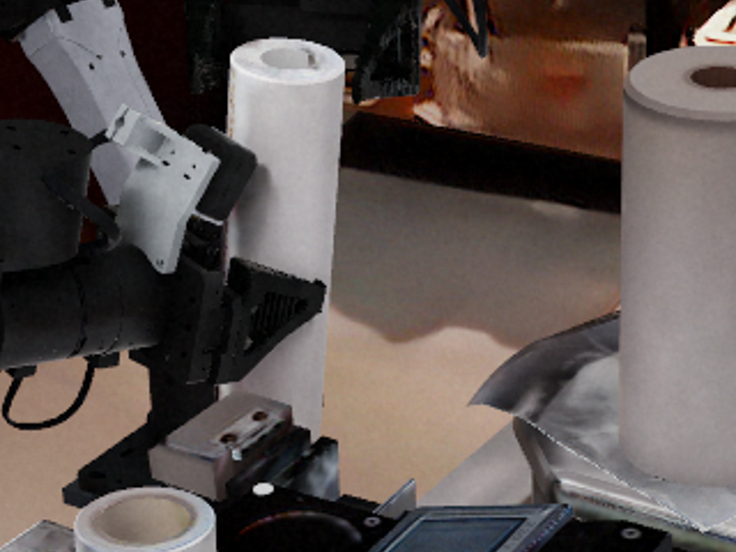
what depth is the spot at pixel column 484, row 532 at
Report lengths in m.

1.17 metres

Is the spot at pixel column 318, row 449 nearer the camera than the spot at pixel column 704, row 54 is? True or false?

true

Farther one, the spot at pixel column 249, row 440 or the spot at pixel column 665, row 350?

the spot at pixel column 665, row 350

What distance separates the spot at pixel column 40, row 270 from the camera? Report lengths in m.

1.43 metres

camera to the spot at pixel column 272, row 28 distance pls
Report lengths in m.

1.62 metres

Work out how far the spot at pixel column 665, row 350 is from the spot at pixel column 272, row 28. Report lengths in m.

0.31 metres

